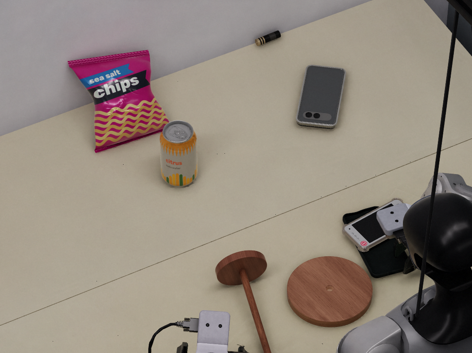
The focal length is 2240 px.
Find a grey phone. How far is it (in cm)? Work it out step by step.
Position in the image: (321, 92)
Endpoints: (300, 92), (341, 100)
Apparent span = √((341 − 300)² + (100 − 92)²) = 42 px
Real span ≈ 7.6 cm
Distance from the camera = focal length × real span ÷ apparent span = 2240 × 7.6 ÷ 42 = 405.3 cm
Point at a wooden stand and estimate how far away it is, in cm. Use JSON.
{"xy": [230, 268], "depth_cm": 375.5}
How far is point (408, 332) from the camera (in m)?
3.352
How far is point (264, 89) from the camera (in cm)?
413.0
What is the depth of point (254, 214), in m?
3.921
